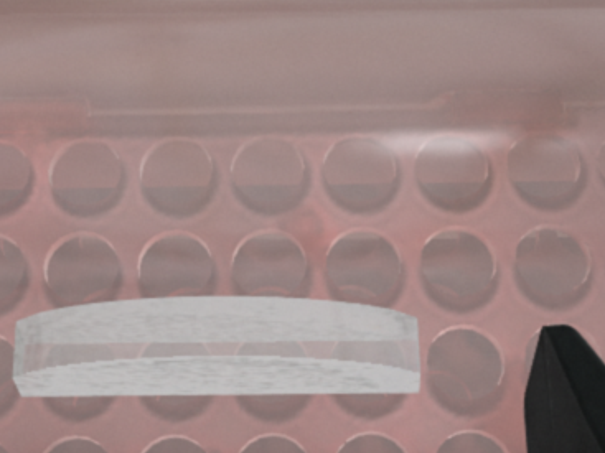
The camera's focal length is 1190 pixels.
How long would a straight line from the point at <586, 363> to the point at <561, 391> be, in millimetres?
4 mm
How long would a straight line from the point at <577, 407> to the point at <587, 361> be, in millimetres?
7 mm
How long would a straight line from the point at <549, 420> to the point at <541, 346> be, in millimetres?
8 mm
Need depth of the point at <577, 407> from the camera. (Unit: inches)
4.3 in
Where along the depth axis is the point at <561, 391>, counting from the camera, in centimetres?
11.5 cm
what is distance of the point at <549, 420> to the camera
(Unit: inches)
4.7 in
